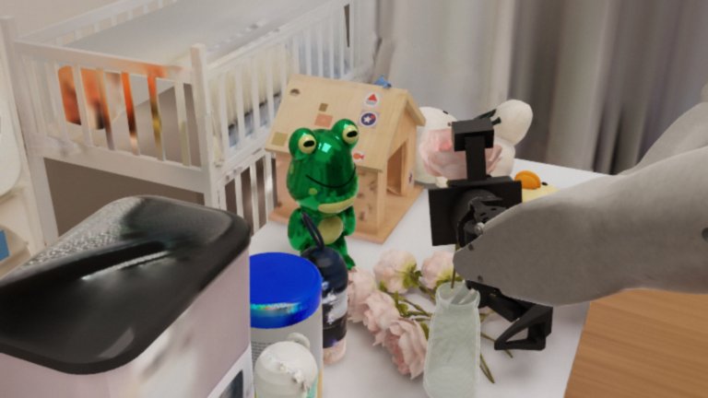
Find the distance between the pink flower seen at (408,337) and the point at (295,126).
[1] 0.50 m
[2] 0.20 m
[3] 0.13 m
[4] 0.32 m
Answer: [1] 0.50 m
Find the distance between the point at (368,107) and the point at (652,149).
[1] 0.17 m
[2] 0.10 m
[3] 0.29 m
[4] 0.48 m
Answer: [4] 0.48 m
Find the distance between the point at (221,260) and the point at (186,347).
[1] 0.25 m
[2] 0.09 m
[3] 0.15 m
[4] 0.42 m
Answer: [2] 0.09 m
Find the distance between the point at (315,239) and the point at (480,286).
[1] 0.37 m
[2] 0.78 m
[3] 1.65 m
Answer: [1] 0.37 m
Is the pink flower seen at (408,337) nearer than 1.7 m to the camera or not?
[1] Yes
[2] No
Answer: [1] Yes
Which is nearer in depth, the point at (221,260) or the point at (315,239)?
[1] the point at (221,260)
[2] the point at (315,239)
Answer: [1] the point at (221,260)
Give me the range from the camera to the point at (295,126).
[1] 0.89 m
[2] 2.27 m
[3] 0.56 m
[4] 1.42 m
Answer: [4] 1.42 m
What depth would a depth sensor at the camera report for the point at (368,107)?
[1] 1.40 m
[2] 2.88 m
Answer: [1] 1.40 m
